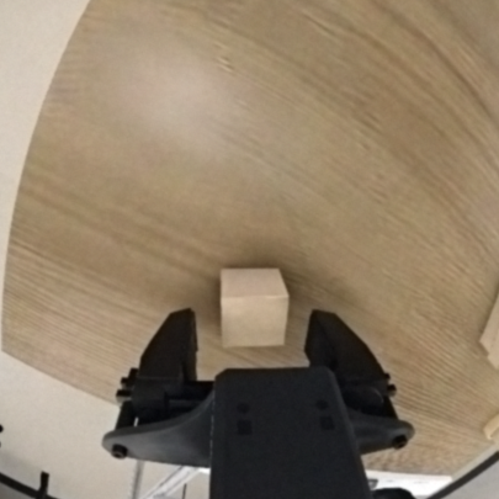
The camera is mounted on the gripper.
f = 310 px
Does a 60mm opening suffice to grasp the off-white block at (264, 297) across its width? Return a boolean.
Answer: True
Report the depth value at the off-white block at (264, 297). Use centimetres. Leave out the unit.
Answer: 13.5
